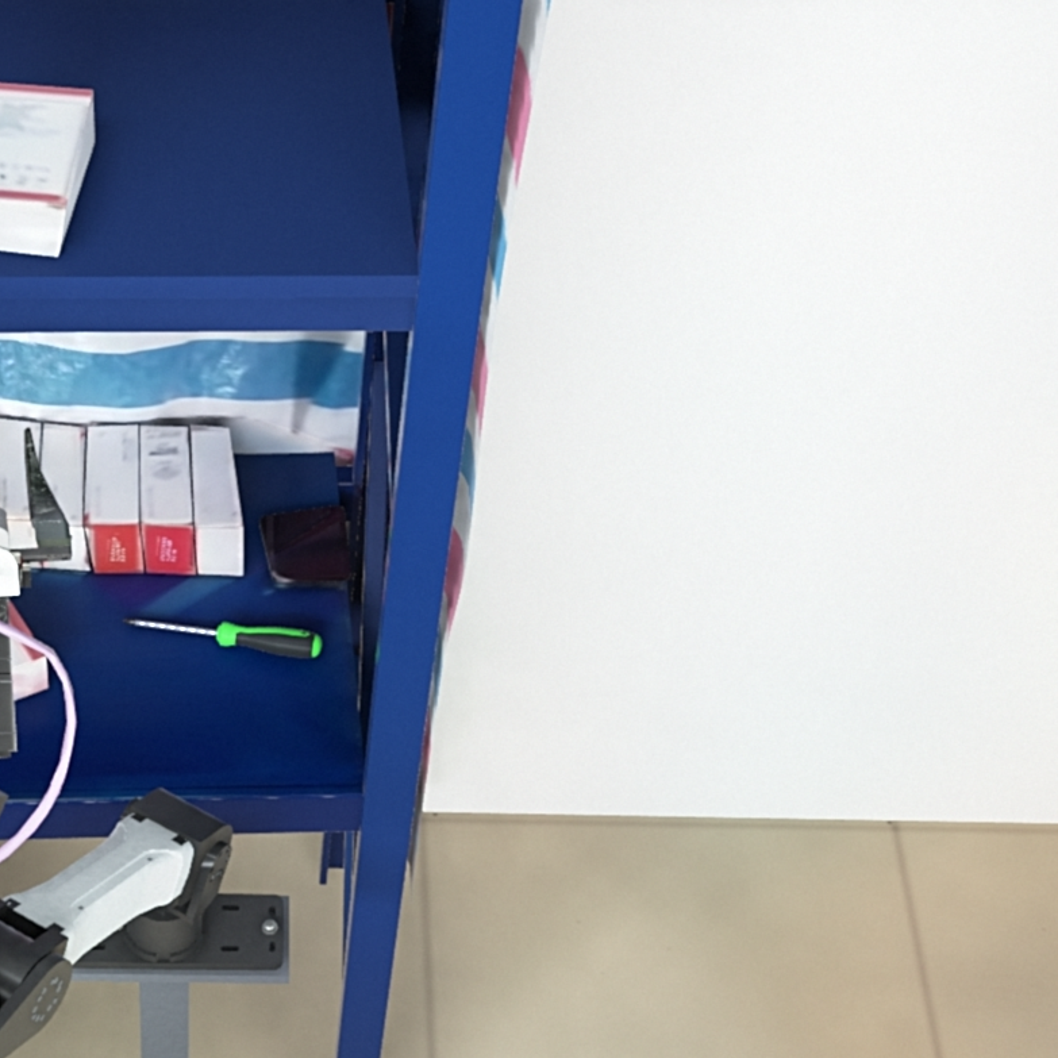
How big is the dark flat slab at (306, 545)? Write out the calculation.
Actual size ≈ 8.1 cm
Edges: (264, 550), (348, 542)
Apparent size = √((348 - 264)² + (550 - 542)²) = 84 px
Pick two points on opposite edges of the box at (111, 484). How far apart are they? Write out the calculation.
Actual size ≈ 14.4 cm
Edges: (109, 425), (114, 572)
Apparent size = √((114 - 109)² + (572 - 425)²) = 147 px
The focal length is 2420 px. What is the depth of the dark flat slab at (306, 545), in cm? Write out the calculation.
Distance from the camera = focal length × actual size / apparent size = 2420 × 8.1 / 84 = 233.4 cm
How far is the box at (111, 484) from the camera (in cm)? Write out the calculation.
Distance from the camera = focal length × actual size / apparent size = 2420 × 14.4 / 147 = 237.1 cm
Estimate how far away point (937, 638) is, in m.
2.768
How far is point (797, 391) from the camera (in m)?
2.448
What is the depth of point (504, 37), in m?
1.496
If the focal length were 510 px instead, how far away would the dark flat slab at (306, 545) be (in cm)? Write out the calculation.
Distance from the camera = focal length × actual size / apparent size = 510 × 8.1 / 84 = 49.2 cm
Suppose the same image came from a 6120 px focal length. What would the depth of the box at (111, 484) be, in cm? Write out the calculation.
Distance from the camera = focal length × actual size / apparent size = 6120 × 14.4 / 147 = 599.5 cm
